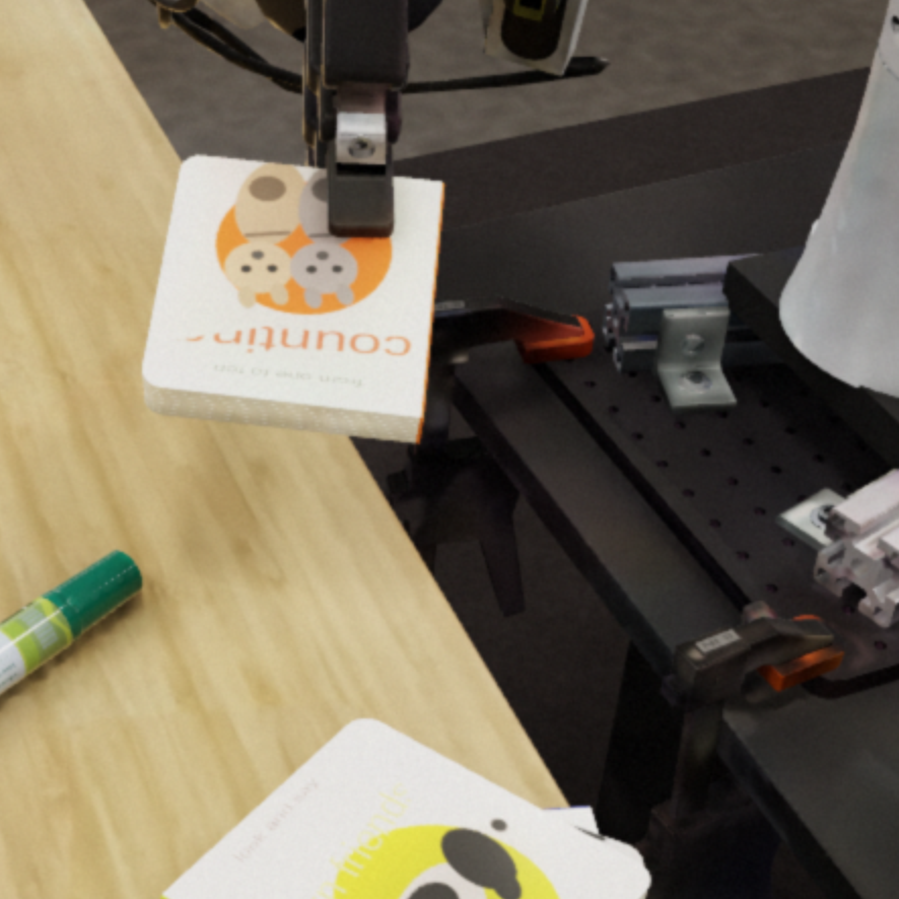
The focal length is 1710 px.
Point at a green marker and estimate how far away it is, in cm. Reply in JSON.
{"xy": [3, 656], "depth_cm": 55.7}
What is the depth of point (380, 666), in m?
0.574
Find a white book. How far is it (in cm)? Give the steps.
Pixel: (268, 283)
Opposite edges: (158, 282), (432, 312)
Size in the image = sqrt((432 - 158)**2 + (312 - 282)**2) = 276 px
Actual size ~ 8.9 cm
Depth = focal length * actual size / size in the image = 1710 * 8.9 / 276 = 55.1 cm
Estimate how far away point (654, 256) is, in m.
1.049
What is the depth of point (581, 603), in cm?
188.9
